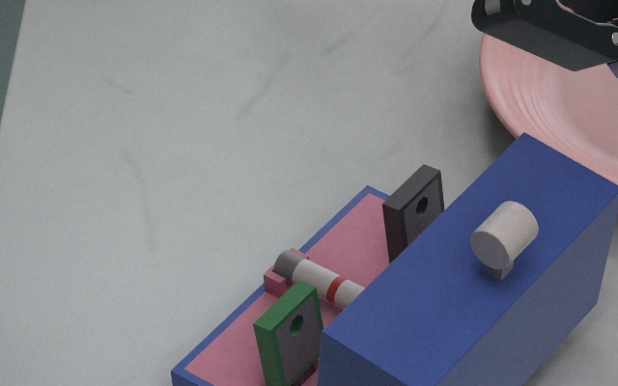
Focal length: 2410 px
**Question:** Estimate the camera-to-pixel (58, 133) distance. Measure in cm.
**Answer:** 113.2 cm

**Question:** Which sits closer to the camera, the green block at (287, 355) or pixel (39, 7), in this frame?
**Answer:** The green block at (287, 355)

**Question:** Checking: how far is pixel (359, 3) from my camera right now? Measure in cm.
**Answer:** 119.2 cm

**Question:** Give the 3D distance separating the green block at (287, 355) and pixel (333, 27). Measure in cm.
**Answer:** 26.5 cm

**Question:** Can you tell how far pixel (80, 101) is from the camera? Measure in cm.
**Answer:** 114.9 cm

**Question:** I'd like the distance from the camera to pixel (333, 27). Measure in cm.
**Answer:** 117.9 cm

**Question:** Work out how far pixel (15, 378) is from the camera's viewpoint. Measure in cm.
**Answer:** 101.7 cm

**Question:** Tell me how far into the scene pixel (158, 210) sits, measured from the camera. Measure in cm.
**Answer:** 108.9 cm

